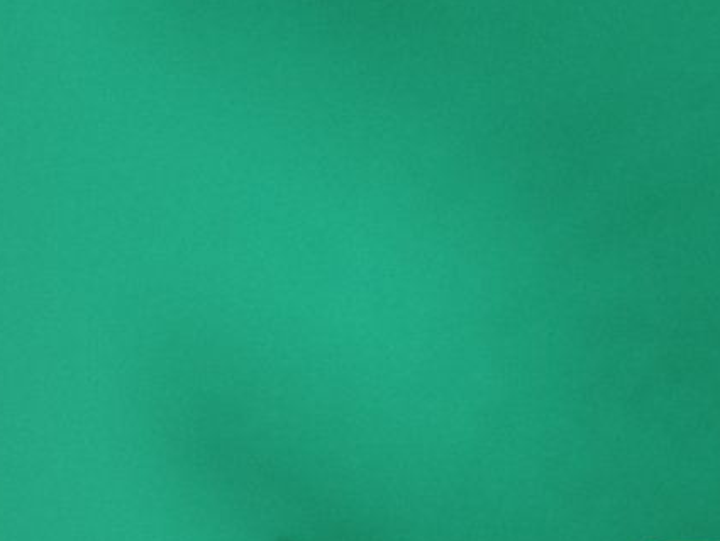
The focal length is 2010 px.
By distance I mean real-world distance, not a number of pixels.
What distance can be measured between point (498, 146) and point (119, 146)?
0.180 ft

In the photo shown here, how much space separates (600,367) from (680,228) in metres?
0.01

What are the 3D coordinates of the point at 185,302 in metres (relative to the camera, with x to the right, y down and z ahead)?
(-0.017, 0.003, 0.201)

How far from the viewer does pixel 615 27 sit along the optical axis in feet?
0.49

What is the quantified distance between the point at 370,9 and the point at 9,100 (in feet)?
0.20

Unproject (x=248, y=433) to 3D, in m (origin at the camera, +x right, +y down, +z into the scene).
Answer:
(-0.011, 0.016, 0.198)

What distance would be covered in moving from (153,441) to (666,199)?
3.12 inches

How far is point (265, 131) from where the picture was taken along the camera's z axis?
0.19m

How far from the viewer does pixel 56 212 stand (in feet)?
0.71

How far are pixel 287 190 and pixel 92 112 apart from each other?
0.103 ft

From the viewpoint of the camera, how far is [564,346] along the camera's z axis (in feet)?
0.53

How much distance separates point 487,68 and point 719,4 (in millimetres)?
25

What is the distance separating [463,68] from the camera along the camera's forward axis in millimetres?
164

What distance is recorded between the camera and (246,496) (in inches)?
7.89

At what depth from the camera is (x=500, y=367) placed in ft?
0.55

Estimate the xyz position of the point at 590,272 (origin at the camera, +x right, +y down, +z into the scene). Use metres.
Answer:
(0.018, 0.000, 0.158)

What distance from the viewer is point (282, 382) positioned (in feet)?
0.63

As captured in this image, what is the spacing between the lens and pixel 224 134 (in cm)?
19.0
